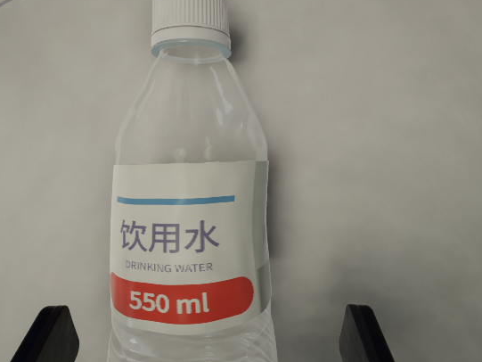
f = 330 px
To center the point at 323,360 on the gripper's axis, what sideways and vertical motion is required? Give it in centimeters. Right by 5.7 centimeters and down by 8.1 centimeters.
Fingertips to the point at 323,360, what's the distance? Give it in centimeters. About 10.2 centimeters.
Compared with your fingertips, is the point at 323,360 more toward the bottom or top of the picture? Bottom.
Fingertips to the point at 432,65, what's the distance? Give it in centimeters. About 15.0 centimeters.
